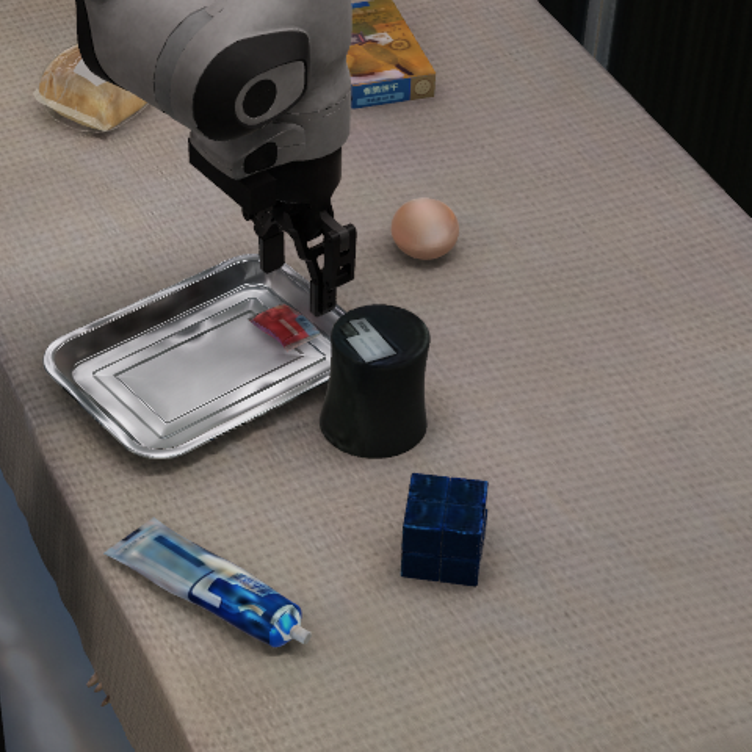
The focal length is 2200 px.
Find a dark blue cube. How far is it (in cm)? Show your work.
Position in the image: (451, 555)
Endpoints: (437, 581), (450, 477)
Apparent size = sqrt((450 - 437)**2 + (581 - 477)**2) = 105 px
Real size ~ 8.1 cm
Distance from the camera = focal length * real size / apparent size = 2200 * 8.1 / 105 = 169.7 cm
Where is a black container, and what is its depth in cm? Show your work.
Position in the image: (373, 400)
Endpoints: (372, 458), (377, 304)
Apparent size = sqrt((377 - 372)**2 + (458 - 304)**2) = 154 px
Real size ~ 12.8 cm
Distance from the camera = focal length * real size / apparent size = 2200 * 12.8 / 154 = 182.9 cm
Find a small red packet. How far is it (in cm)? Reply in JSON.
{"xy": [289, 331], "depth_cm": 192.1}
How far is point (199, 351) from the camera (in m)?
1.920
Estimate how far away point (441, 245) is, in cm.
199.4
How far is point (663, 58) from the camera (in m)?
2.784
